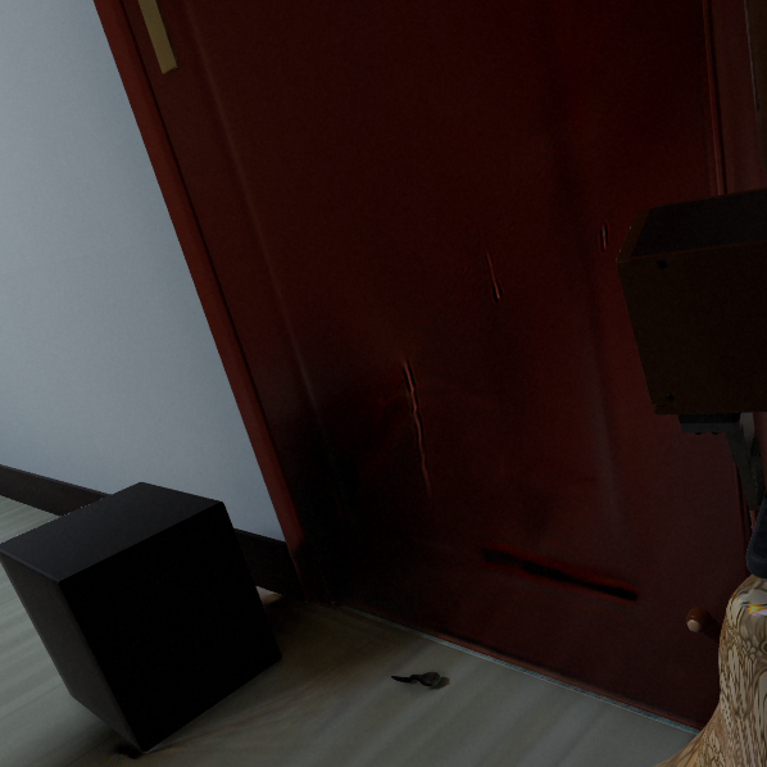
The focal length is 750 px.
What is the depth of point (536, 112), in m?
0.71
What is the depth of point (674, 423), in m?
0.76
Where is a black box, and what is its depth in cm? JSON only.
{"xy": [139, 553], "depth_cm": 109.5}
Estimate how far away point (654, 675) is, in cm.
94.3
